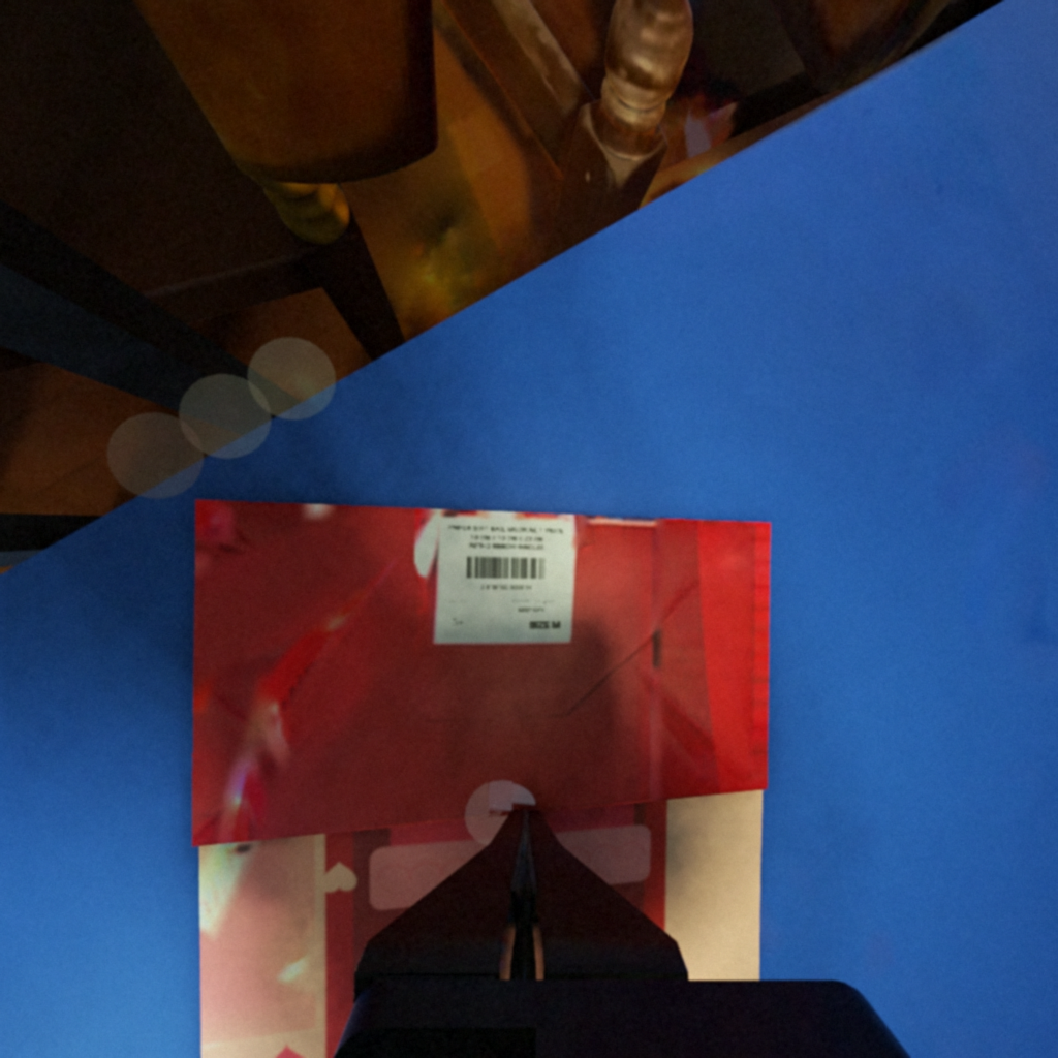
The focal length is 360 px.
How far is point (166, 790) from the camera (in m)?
0.111
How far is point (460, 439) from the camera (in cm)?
12.1
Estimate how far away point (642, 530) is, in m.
0.128
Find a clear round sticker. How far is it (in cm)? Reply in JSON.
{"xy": [504, 788], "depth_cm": 12.0}
